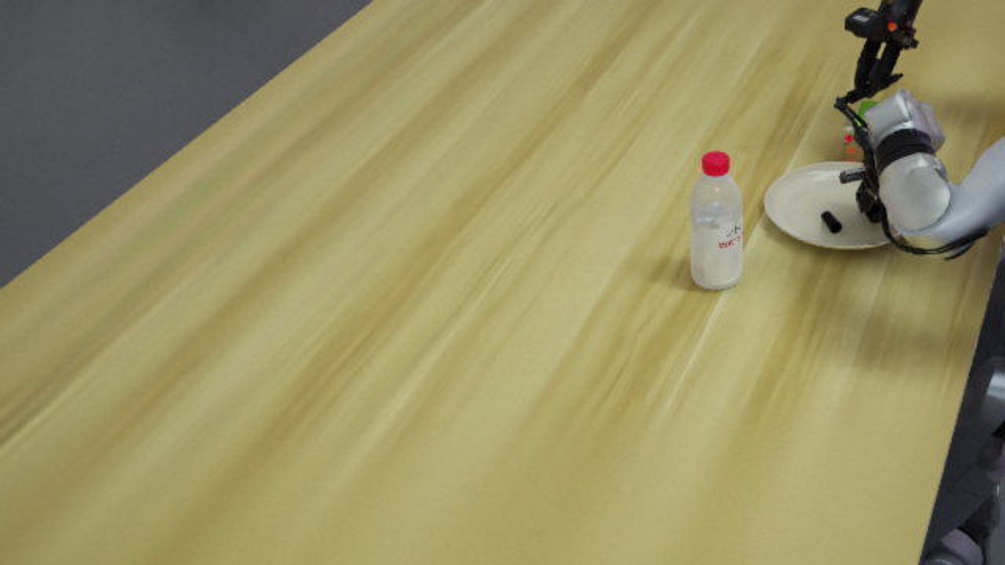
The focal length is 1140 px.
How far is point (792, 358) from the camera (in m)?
1.250
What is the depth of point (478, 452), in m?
1.191
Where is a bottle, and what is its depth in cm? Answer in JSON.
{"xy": [724, 223], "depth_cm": 130.3}
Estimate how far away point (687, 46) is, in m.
1.890
